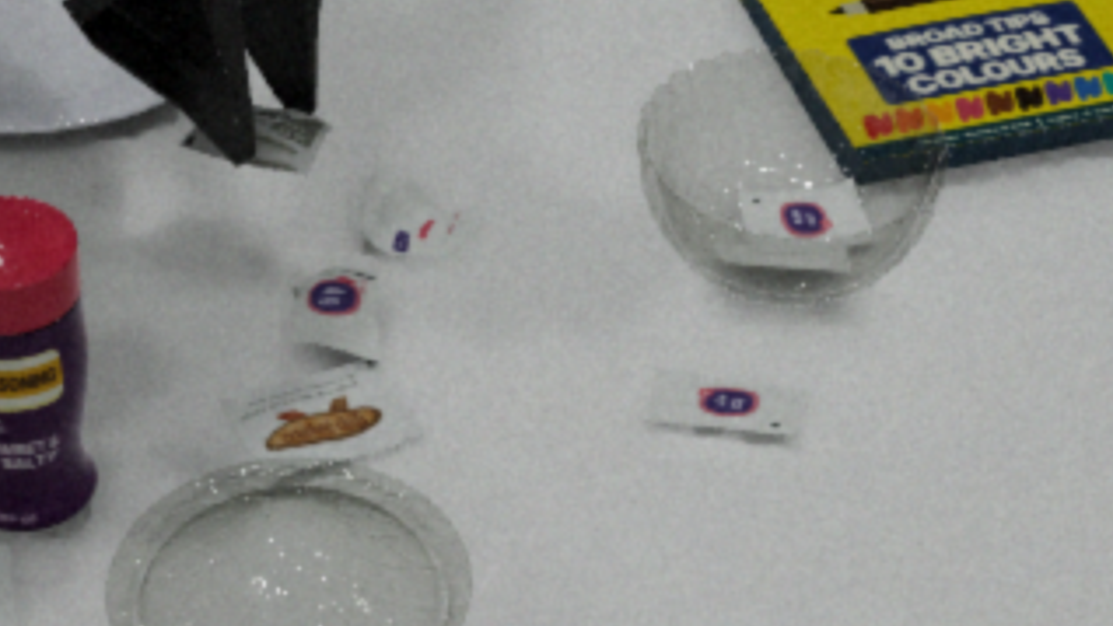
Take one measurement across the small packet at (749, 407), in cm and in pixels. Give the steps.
True span ≈ 6.0 cm
Edge pixels: (651, 395), (804, 414)
Span in the image = √((804 − 651)² + (414 − 395)²) = 154 px
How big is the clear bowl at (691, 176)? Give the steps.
True span ≈ 12.1 cm
Edge pixels: (640, 176), (945, 176)
Span in the image = 945 − 640 = 305 px
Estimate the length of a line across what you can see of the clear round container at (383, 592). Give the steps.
True span ≈ 12.5 cm
Edge pixels: (105, 589), (471, 589)
Span in the image = 471 − 105 = 366 px
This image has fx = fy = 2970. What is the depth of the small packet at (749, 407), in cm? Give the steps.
Depth = focal length × true span / span in the image = 2970 × 6.0 / 154 = 115.7 cm
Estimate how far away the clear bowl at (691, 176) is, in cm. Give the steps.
Depth = focal length × true span / span in the image = 2970 × 12.1 / 305 = 117.8 cm
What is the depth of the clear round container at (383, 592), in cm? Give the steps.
Depth = focal length × true span / span in the image = 2970 × 12.5 / 366 = 101.4 cm
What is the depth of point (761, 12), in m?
1.331
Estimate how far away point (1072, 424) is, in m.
1.170
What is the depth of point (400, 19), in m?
1.312
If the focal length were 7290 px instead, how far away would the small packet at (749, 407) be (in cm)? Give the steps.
Depth = focal length × true span / span in the image = 7290 × 6.0 / 154 = 284.0 cm
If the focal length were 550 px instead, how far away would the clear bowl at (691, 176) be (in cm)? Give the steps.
Depth = focal length × true span / span in the image = 550 × 12.1 / 305 = 21.8 cm
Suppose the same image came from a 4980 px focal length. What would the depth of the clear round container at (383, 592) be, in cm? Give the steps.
Depth = focal length × true span / span in the image = 4980 × 12.5 / 366 = 170.1 cm
